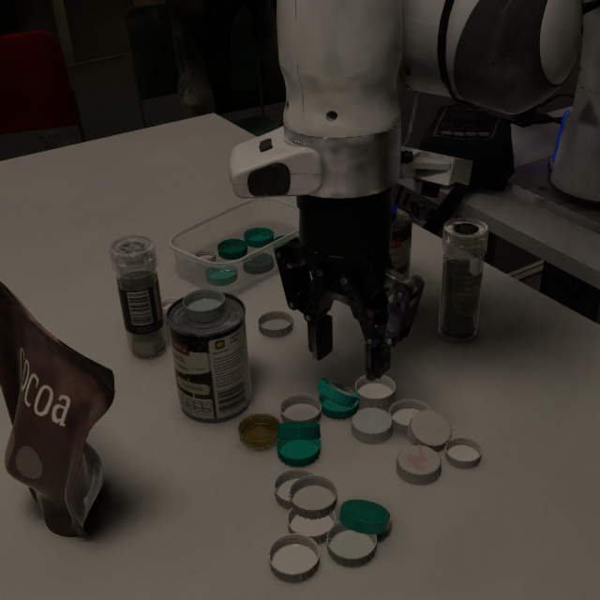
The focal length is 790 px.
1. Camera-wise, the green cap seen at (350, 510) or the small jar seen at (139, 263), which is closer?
the green cap
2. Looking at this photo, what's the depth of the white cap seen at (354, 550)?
about 627 millimeters
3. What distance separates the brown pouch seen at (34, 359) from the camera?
about 605 millimeters
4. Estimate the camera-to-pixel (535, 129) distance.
about 1373 millimeters
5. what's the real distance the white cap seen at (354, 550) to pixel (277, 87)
about 2014 millimeters
